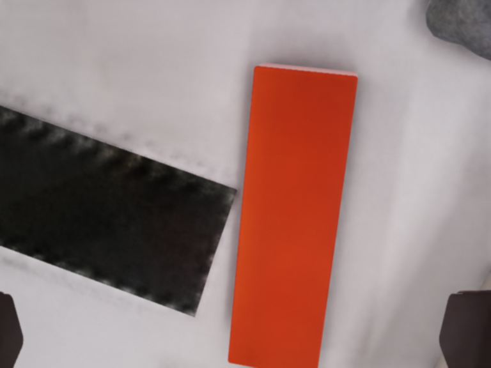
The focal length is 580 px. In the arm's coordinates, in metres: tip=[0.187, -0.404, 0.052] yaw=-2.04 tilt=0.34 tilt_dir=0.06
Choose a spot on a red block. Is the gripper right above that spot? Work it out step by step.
Red block: at (293, 174)
Spot straight below the gripper: (276, 208)
Offset right in the image ≈ 0.005 m
Offset up in the image ≈ 0.010 m
Image right, in the arm's axes = (cos(yaw), sin(yaw)) = (cos(-2.04), sin(-2.04)) = (-0.452, -0.892)
Image up, in the arm's axes = (-sin(yaw), cos(yaw)) = (0.892, -0.452)
Move = offset right × image right + offset up × image up = 0.005 × (-0.452, -0.892) + 0.010 × (0.892, -0.452) = (0.007, -0.009) m
Goal = tip + move = (0.187, -0.404) + (0.007, -0.009) = (0.194, -0.413) m
Length of the move = √(0.007² + (-0.009)²) = 0.011 m
Lined up (within 0.02 m)? 0.011 < 0.02, so yes
